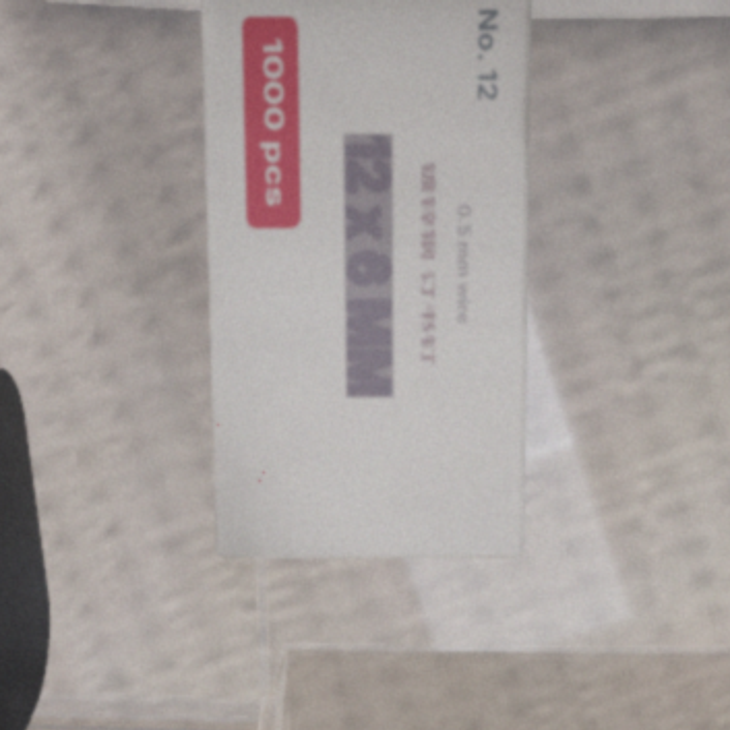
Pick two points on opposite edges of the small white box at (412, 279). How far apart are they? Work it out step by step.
Actual size: about 3.0 cm
Edges: (208, 279), (526, 279)
Size in pixels = 526 - 208 = 318 px
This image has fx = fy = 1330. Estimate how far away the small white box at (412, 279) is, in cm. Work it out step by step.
Depth = focal length * actual size / size in pixels = 1330 * 3.0 / 318 = 12.5 cm
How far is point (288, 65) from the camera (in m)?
0.121
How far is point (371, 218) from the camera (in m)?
0.123
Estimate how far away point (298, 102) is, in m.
0.122
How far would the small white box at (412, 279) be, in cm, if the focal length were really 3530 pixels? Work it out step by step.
Depth = focal length * actual size / size in pixels = 3530 * 3.0 / 318 = 33.3 cm
